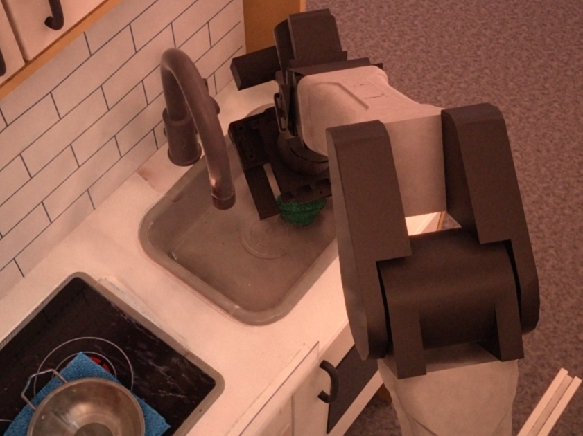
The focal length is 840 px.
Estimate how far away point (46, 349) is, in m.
0.780
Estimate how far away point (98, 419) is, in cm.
72.9
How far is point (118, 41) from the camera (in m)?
0.755
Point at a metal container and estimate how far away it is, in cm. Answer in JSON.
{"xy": [65, 415], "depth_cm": 72.6}
